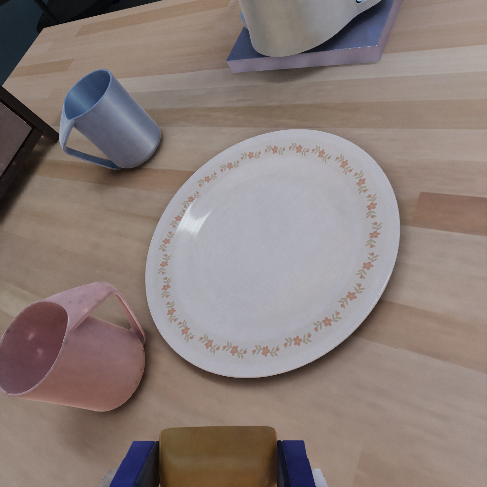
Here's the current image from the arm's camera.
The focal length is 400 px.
In this picture, the pink cup @ column 43, row 348 is left of the gripper or right?
left

In this picture, the blue cup @ column 112, row 112 is left of the gripper or right?
left

Please say distance from gripper finger tip until the white plate @ column 223, row 288. [cm]
21.3

Ignoring left-right and up-down, how far ahead of the fingers along the gripper's axis is the pink cup @ column 43, row 348 in cm?
19.4

Is the blue cup @ column 112, row 112 still farther away than 20cm along the line the tool tip is pointing? Return a boolean.
true

